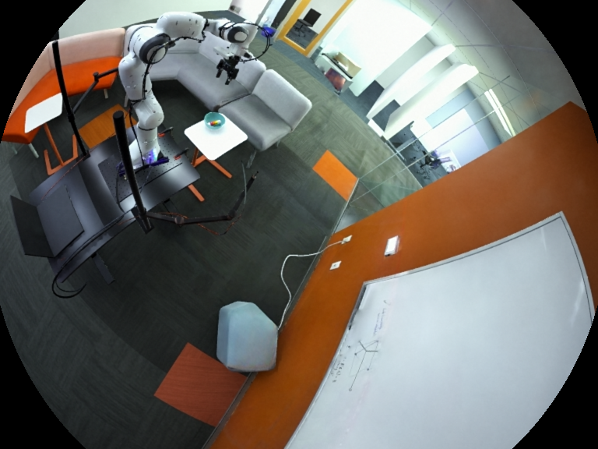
Answer this for the image: the blue pouf at (240, 342) closer to the camera than the grey lounge chair at (271, 107)? -> Yes.
Guess how far the side table at (65, 163) is from the lens. -> About 113.5 centimetres from the camera.
Checking: how far is the point at (211, 281) from my camera right now? -> Maybe 167.7 centimetres.
Quick one: the point at (425, 323) or the point at (312, 294), which is farther out from the camera? -> The point at (312, 294) is deeper.
The point at (512, 266) and the point at (291, 179): which is further from the camera? -> The point at (291, 179) lies farther out.
Give me the range from the camera to the point at (82, 158). -> That's 73.1 centimetres.
